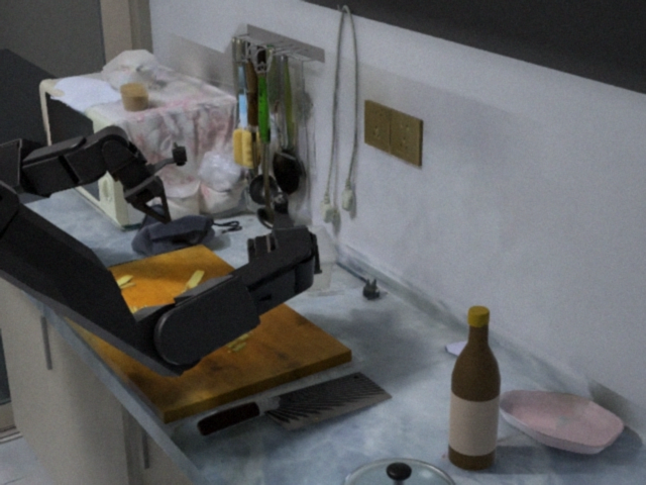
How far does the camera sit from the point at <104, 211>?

2.4 m.

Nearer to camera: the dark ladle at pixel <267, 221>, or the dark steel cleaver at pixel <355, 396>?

The dark steel cleaver.

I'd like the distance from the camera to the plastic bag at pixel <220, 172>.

2.3 m.

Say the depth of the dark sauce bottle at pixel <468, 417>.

1.5 m.

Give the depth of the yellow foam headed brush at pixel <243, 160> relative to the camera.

2.2 m.

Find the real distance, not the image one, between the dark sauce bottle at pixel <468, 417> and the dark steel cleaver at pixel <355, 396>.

0.3 m.

